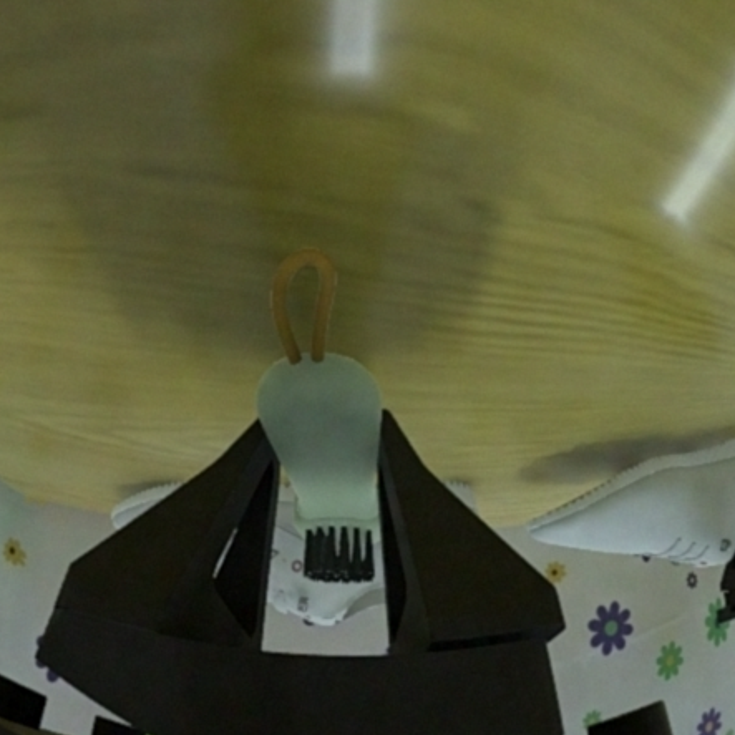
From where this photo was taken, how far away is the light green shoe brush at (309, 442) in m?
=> about 0.096m
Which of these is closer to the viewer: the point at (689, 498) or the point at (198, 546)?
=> the point at (198, 546)
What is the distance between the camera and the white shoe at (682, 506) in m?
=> about 0.217m
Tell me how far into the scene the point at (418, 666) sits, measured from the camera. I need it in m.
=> about 0.043m
